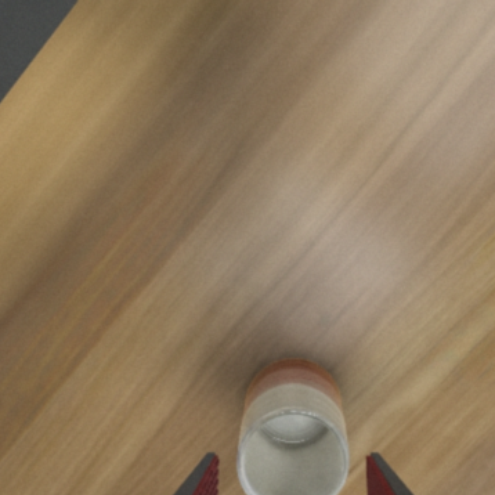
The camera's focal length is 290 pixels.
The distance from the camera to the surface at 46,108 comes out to 10 inches.
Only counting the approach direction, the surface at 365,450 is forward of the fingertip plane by 4 inches.
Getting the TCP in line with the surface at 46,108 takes 8 inches to the left and 10 inches up.
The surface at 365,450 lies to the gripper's right.
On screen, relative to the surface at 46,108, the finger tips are lower.
